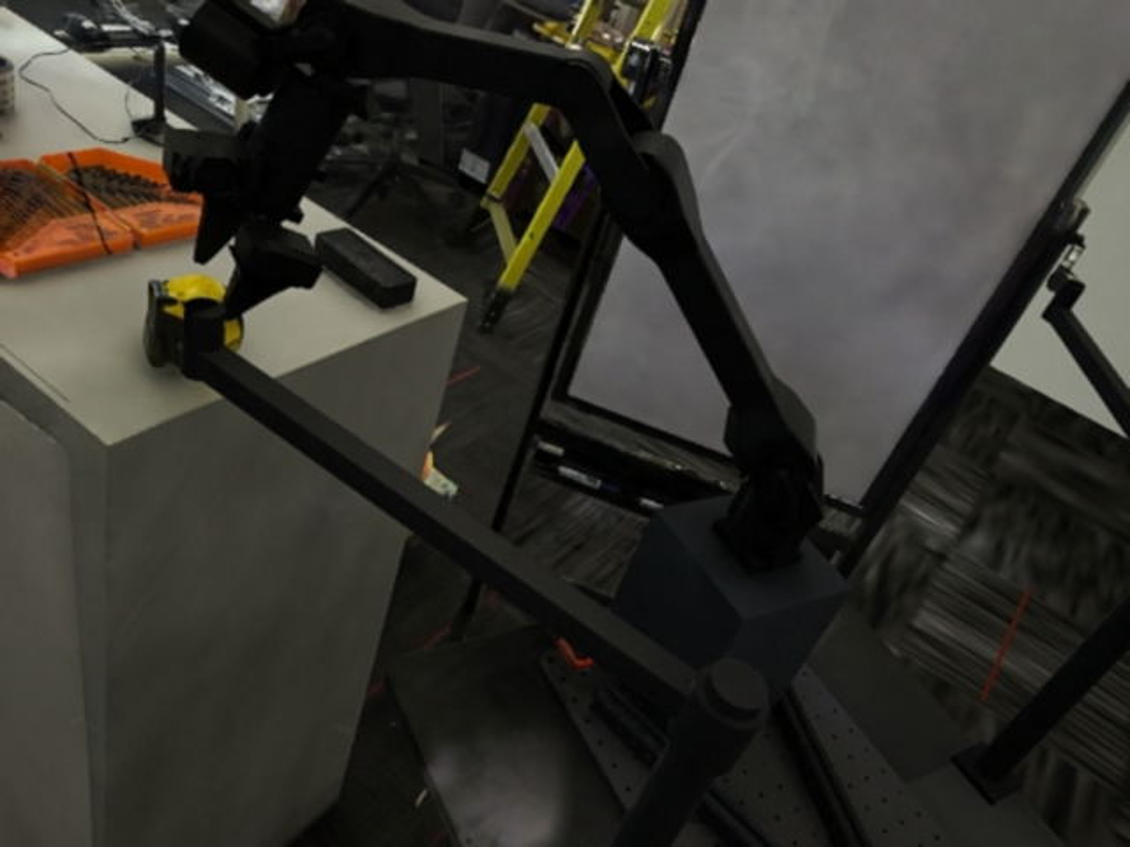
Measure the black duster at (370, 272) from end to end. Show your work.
True size ≈ 13.1 cm
Opposite edges: (316, 232), (410, 301)
Size in the image = √((410 - 316)² + (301 - 232)²) = 117 px
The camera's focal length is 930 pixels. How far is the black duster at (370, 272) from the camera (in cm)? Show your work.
Distance from the camera = focal length × true size / size in the image = 930 × 13.1 / 117 = 104.1 cm
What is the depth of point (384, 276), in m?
1.011
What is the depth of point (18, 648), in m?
0.989
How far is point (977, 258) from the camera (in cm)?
137.1
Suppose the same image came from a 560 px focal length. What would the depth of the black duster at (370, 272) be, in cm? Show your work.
Distance from the camera = focal length × true size / size in the image = 560 × 13.1 / 117 = 62.7 cm
